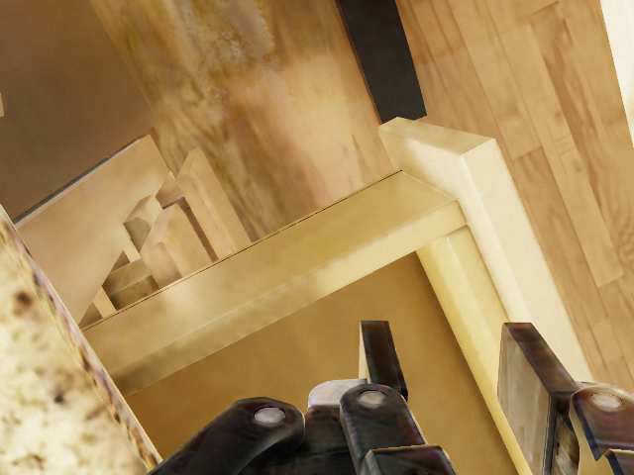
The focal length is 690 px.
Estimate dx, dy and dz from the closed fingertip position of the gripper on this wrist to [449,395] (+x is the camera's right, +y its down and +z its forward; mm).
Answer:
(55, 73, 278)

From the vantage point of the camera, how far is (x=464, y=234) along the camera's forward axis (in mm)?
313

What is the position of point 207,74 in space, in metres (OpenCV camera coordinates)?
(-0.173, -0.258, 1.087)

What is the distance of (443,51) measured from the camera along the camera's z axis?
3.698ft

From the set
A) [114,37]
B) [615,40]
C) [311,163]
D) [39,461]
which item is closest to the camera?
[39,461]

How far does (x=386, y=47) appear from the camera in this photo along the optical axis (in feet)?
3.532

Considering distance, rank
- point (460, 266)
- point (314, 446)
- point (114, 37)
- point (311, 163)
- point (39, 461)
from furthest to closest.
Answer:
point (311, 163), point (114, 37), point (460, 266), point (39, 461), point (314, 446)

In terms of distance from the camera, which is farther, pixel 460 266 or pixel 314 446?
pixel 460 266

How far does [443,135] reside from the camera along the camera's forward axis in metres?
0.322

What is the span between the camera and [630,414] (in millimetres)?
118

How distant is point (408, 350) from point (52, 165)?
0.243 meters

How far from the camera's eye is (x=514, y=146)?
1.179m

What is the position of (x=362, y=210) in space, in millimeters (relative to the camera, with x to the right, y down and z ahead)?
(24, -15, 367)

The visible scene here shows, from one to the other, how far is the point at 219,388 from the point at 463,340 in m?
0.152

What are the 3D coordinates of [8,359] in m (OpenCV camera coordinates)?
(-0.099, 0.039, 0.221)

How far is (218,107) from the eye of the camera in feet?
3.611

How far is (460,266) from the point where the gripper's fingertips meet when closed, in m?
0.152

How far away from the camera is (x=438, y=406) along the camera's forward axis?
448 millimetres

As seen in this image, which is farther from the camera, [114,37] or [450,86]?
[450,86]

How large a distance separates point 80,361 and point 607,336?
1.232 metres

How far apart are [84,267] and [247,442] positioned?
0.351m

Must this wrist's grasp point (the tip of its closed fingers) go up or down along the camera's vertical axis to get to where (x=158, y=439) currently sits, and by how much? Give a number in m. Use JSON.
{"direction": "down", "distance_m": 0.096}

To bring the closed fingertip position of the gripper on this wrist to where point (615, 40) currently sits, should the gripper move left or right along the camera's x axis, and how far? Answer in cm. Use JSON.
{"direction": "right", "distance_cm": 9.3}

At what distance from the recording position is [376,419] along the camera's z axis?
0.377 feet

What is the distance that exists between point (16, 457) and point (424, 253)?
9.40 inches

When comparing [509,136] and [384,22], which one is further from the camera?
[509,136]

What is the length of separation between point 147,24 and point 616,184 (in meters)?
0.843
